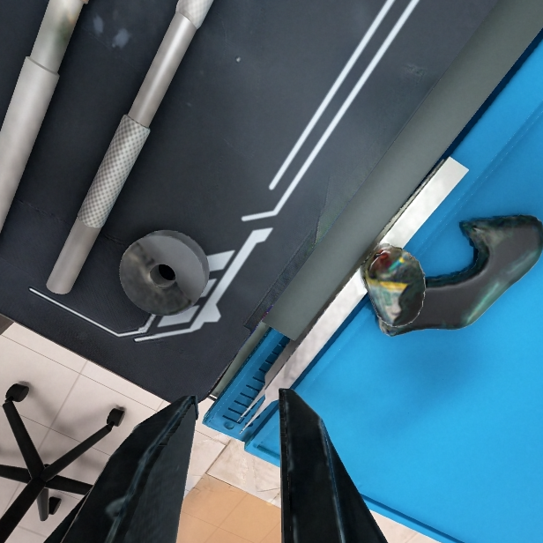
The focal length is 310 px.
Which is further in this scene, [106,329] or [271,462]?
[271,462]

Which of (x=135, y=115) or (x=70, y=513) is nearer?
(x=70, y=513)

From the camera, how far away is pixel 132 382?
13.3cm

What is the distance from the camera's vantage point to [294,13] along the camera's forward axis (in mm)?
89

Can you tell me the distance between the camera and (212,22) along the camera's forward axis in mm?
90

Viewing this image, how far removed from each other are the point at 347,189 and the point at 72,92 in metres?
0.093

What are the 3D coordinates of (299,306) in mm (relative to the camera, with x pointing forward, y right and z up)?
(128, 11, -14)

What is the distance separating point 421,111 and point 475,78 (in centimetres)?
1.8

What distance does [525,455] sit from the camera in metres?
0.166

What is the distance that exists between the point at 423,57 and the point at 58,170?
4.80 inches

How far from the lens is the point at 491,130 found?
0.108 meters

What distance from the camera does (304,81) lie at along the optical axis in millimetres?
95

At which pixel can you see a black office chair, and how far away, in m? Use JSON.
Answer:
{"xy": [38, 475], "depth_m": 1.053}

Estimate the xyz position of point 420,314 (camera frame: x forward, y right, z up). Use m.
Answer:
(0.133, 0.064, -0.018)

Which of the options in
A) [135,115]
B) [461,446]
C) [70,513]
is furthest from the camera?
[461,446]

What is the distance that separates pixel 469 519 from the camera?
0.183 metres

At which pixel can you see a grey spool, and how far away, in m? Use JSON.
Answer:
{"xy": [137, 263], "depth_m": 0.106}

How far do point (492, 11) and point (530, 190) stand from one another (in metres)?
0.065

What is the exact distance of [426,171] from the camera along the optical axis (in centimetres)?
10.9

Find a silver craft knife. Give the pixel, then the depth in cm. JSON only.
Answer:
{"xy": [127, 155], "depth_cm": 9.6}
